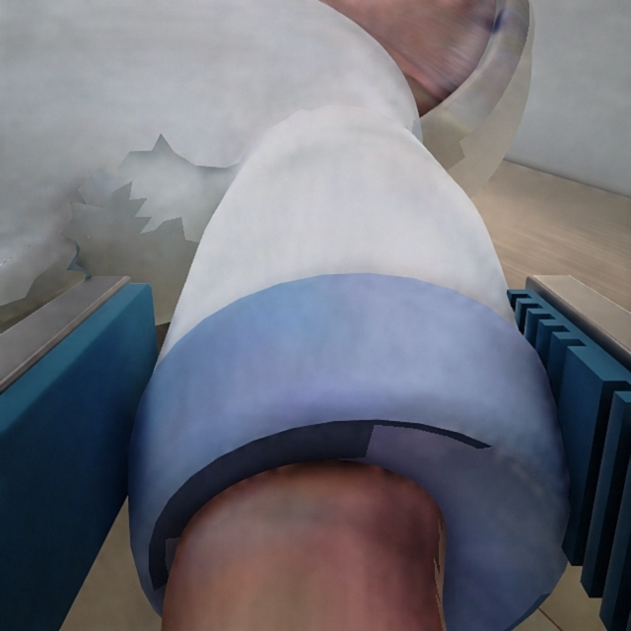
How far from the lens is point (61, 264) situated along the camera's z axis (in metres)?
0.13

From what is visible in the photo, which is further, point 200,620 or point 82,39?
point 82,39

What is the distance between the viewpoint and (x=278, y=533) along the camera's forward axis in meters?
0.05

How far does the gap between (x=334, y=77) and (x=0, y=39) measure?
0.08 metres

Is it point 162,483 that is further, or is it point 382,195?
point 382,195

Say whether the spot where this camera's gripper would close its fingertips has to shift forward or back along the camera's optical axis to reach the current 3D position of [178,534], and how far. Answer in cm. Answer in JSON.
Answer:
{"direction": "back", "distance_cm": 2.3}

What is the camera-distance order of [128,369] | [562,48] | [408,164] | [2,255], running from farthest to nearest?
[562,48] → [2,255] → [408,164] → [128,369]

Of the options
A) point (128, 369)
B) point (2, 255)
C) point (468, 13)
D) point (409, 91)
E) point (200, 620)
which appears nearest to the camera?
point (200, 620)

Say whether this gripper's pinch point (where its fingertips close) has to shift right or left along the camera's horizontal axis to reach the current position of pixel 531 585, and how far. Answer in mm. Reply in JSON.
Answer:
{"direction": "right", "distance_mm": 22}

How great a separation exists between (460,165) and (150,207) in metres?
0.14

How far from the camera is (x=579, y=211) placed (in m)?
0.45

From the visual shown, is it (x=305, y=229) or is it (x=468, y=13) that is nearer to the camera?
(x=305, y=229)

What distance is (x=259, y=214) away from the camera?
0.267 feet

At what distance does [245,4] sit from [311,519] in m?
0.16

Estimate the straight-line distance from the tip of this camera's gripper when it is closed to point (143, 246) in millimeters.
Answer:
80

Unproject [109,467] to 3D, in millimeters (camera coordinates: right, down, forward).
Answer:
(-22, 16, 64)

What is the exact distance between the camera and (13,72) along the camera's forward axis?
0.427ft

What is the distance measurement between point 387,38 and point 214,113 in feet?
0.30

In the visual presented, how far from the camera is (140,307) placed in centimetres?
7.4

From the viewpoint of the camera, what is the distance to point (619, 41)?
477 mm

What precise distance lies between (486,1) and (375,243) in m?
0.20

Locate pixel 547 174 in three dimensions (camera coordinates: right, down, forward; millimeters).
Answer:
(219, -133, 553)

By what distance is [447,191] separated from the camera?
0.09 meters

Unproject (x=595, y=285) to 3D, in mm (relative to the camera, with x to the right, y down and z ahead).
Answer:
(150, -16, 315)

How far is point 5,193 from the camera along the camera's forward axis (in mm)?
128

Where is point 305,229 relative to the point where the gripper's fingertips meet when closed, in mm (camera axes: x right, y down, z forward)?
(-3, -16, -11)

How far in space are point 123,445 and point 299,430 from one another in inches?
1.07
